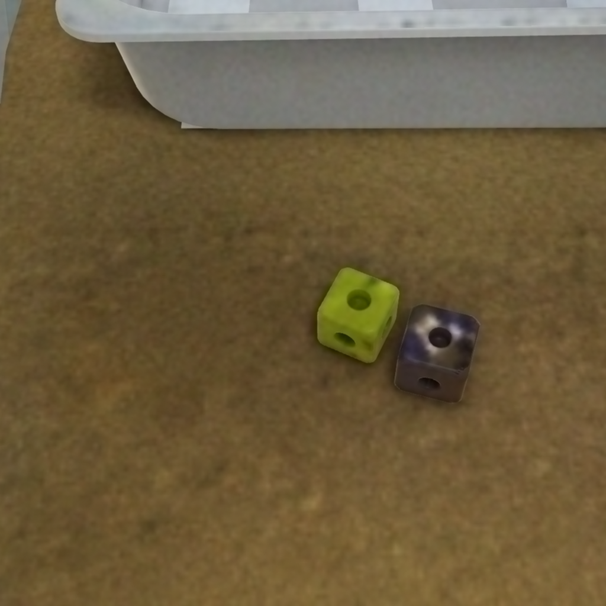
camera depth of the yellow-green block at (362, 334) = 485 millimeters.
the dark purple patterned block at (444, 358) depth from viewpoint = 472 millimeters.
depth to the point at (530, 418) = 493 millimeters.
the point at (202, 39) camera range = 503 millimeters.
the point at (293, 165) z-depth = 580 millimeters.
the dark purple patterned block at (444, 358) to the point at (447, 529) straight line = 82 millimeters.
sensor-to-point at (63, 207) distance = 567 millimeters.
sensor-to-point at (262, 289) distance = 536 millimeters.
